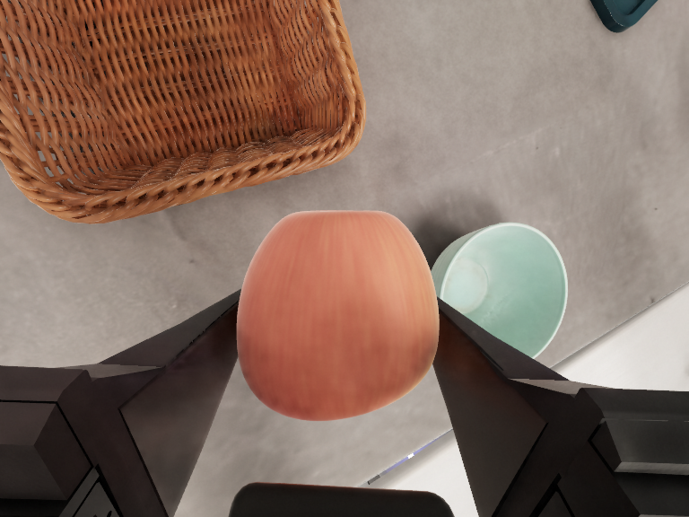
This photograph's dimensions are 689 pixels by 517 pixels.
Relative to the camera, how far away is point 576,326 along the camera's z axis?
335mm

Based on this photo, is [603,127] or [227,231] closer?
[227,231]

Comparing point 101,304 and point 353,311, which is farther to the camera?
point 101,304

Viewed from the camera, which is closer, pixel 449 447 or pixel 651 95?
pixel 449 447

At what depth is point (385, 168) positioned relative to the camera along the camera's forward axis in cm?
26.6

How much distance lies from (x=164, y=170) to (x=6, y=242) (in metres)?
0.12

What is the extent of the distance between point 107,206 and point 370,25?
0.793 feet

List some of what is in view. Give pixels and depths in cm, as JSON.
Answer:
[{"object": "brown wicker basket", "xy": [227, 148], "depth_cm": 21.6}]

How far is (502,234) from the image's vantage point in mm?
260

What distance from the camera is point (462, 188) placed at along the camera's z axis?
286 millimetres

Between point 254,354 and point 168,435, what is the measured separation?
28 millimetres

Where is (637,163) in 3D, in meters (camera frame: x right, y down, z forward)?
(0.328, -0.106, 0.335)

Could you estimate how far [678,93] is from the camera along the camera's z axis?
34.0cm

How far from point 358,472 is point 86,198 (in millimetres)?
308

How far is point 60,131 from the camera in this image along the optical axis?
17.5 cm

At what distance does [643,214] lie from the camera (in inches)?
13.56

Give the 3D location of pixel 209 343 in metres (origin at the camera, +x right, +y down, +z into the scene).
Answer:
(-0.041, 0.026, 0.092)

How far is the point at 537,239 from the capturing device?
9.69 inches
